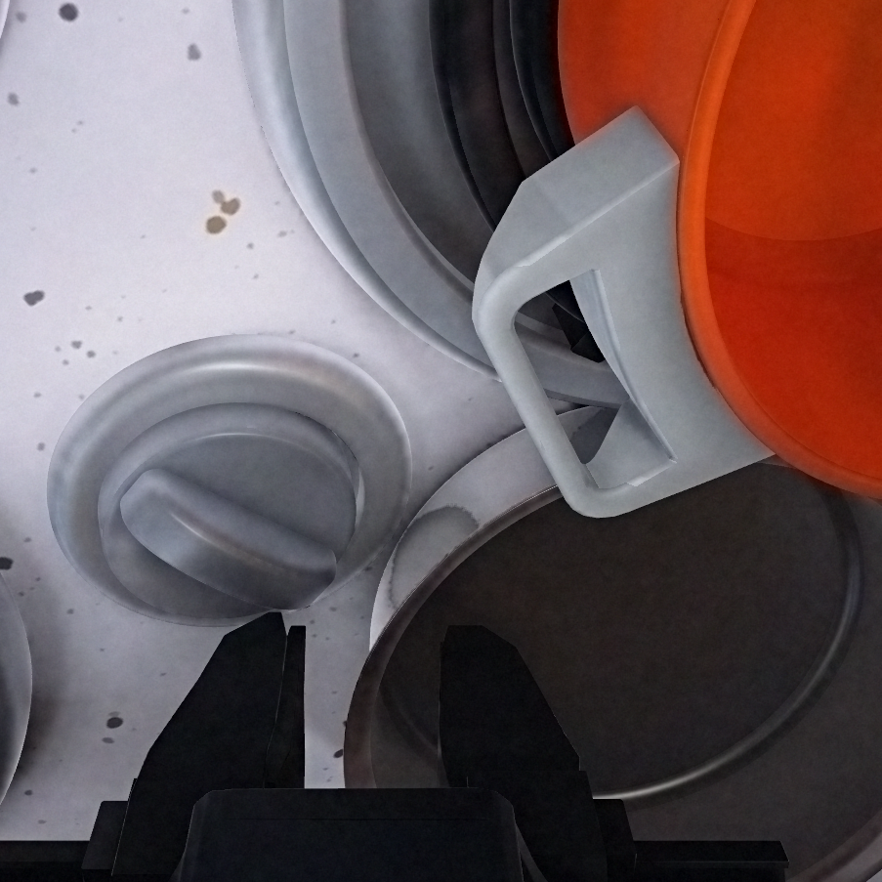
the stove knob located at (213, 536) aperture needed:
3.6 cm.
